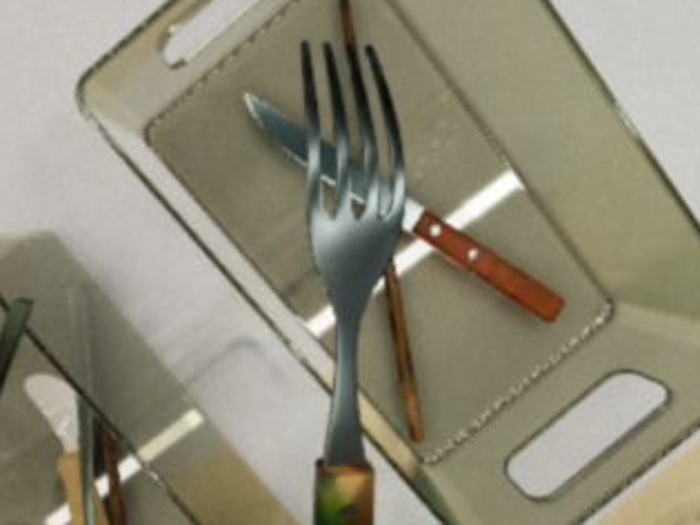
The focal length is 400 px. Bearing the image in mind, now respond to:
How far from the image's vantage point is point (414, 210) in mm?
225

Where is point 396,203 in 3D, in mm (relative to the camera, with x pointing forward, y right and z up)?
(92, 9, 13)

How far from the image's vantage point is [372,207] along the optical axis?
0.09 m

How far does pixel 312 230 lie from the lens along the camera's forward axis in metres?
0.09

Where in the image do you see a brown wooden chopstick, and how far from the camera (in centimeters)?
[405, 352], 23.4 centimeters

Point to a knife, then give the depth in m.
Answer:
[483,270], 0.235 m

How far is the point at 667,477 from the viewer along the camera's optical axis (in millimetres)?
327

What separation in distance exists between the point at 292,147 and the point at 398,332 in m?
0.12

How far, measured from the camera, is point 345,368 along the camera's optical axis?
0.10 metres

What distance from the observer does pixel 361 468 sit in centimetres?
10.2

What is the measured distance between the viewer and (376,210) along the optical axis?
3.56 inches

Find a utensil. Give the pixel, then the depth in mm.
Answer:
[54,410], 195 mm

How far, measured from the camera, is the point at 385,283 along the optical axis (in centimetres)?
22.9

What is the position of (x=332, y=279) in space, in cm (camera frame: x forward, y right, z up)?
(9.2, -0.5, -0.3)

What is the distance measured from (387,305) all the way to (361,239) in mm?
145
